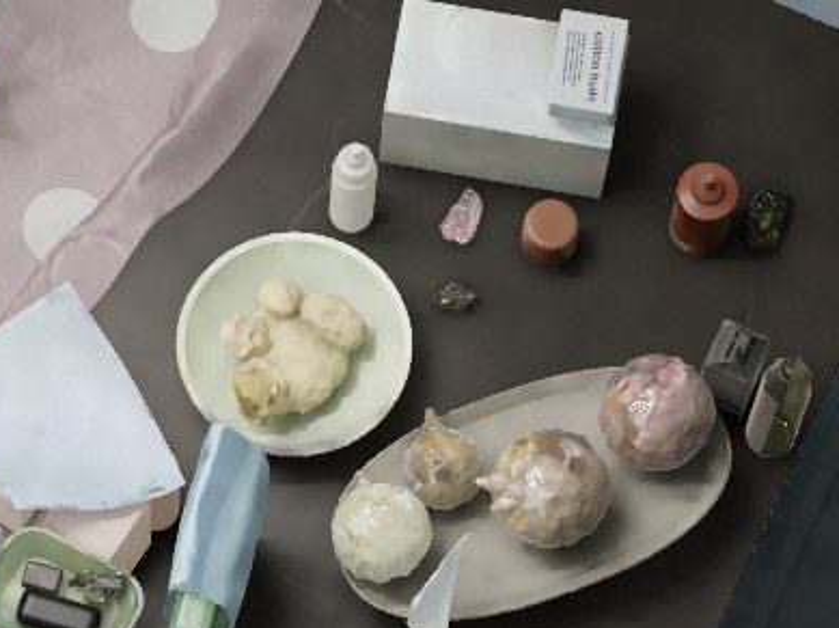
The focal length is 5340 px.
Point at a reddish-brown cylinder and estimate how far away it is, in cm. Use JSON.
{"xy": [553, 251], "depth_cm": 431.3}
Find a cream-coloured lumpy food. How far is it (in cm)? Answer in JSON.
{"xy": [290, 372], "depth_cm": 427.2}
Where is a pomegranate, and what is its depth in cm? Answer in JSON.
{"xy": [658, 415], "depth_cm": 416.6}
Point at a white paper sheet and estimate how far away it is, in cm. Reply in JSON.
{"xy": [72, 406], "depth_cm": 421.5}
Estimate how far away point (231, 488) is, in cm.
406.6
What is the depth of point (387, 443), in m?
4.312
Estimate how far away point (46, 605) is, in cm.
414.3
